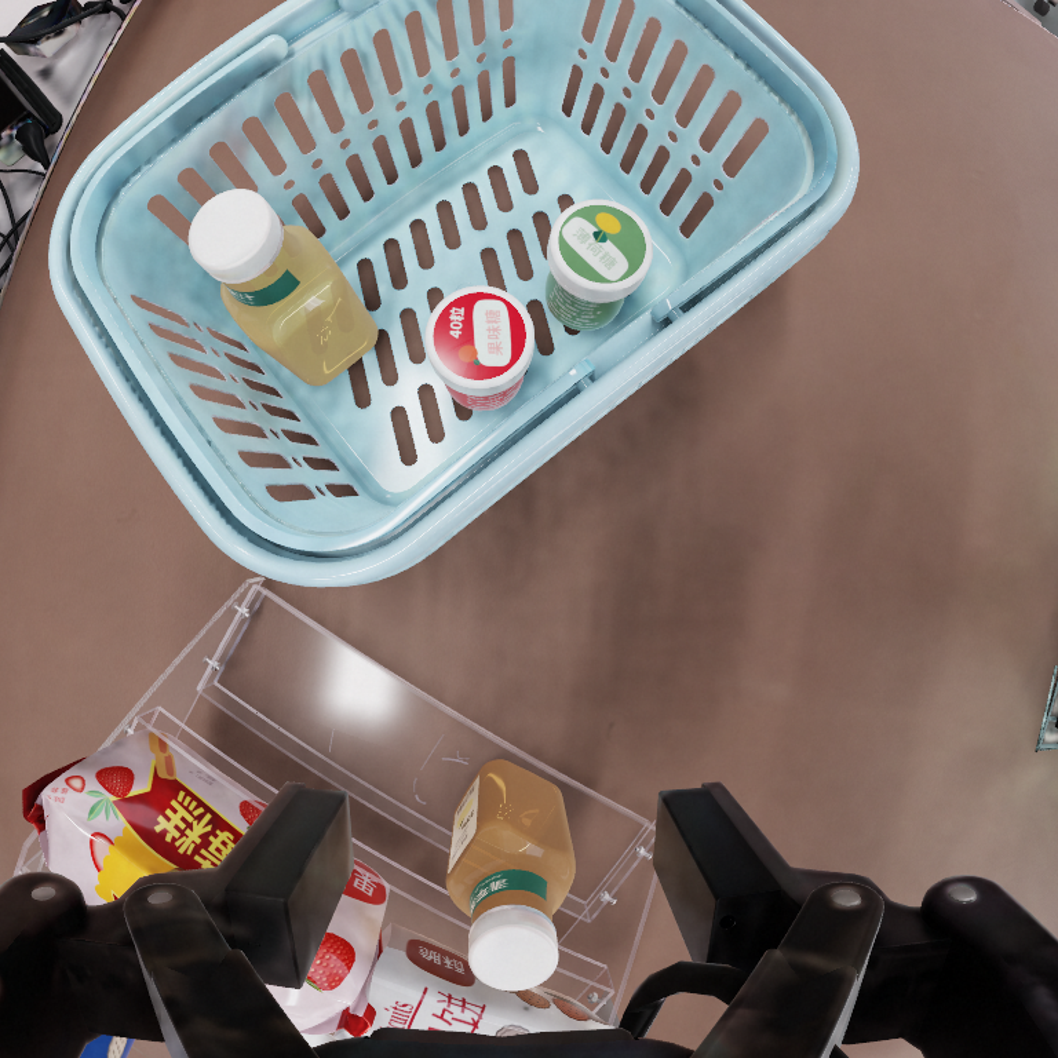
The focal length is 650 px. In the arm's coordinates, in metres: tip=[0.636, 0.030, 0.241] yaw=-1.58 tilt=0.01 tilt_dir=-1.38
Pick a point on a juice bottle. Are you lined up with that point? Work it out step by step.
Juice bottle: at (492, 836)
Where the gripper would land: (500, 632)
Gap right in the image ~ -0.005 m
Gap up in the image ~ -0.087 m
Image right, in the arm's axes = (cos(yaw), sin(yaw)) = (cos(-1.58), sin(-1.58)) = (-0.009, -1.000)
Image up, in the arm's axes = (-sin(yaw), cos(yaw)) = (1.000, -0.009)
Move = gap right * image right + gap up * image up = -0.005 * (-0.009, -1.000) + (-0.087) * (1.000, -0.009) = (-0.087, 0.006) m
Target = tip + move = (0.636, 0.030) + (-0.087, 0.006) = (0.549, 0.036) m
Length of the move = sqrt((-0.087)**2 + 0.006**2) = 0.087 m
Lined up (within 0.02 m)? 0.087 >= 0.02, so no
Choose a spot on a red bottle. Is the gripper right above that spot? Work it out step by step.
Red bottle: at (493, 343)
Where the gripper would land: (500, 632)
Gap right in the image ~ -0.003 m
Gap up in the image ~ 0.156 m
Image right, in the arm's axes = (cos(yaw), sin(yaw)) = (cos(-1.58), sin(-1.58)) = (-0.009, -1.000)
Image up, in the arm's axes = (-sin(yaw), cos(yaw)) = (1.000, -0.009)
Move = gap right * image right + gap up * image up = -0.003 * (-0.009, -1.000) + 0.156 * (1.000, -0.009) = (0.156, 0.002) m
Target = tip + move = (0.636, 0.030) + (0.156, 0.002) = (0.792, 0.032) m
Length of the move = sqrt(0.156**2 + 0.002**2) = 0.156 m
Lined up (within 0.02 m)? 0.156 >= 0.02, so no
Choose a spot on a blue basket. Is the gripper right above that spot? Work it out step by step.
Blue basket: at (489, 455)
Where the gripper would land: (500, 632)
Gap right in the image ~ -0.005 m
Gap up in the image ~ 0.092 m
Image right, in the arm's axes = (cos(yaw), sin(yaw)) = (cos(-1.58), sin(-1.58)) = (-0.009, -1.000)
Image up, in the arm's axes = (-sin(yaw), cos(yaw)) = (1.000, -0.009)
Move = gap right * image right + gap up * image up = -0.005 * (-0.009, -1.000) + 0.092 * (1.000, -0.009) = (0.092, 0.004) m
Target = tip + move = (0.636, 0.030) + (0.092, 0.004) = (0.728, 0.034) m
Length of the move = sqrt(0.092**2 + 0.004**2) = 0.092 m
Lined up (within 0.02 m)? 0.092 >= 0.02, so no
